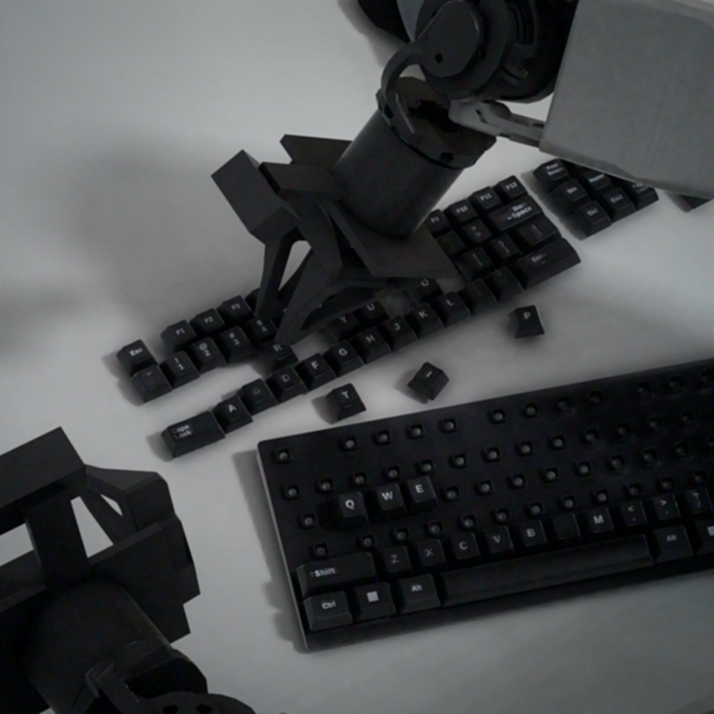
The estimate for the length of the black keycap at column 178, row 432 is 0.03m.
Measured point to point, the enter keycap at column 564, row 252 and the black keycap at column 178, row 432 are 0.26m apart.
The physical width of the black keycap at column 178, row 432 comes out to 0.02m.
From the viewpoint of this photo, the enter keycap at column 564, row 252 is 1.41m away.
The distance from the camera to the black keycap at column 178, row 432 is 1.32m.
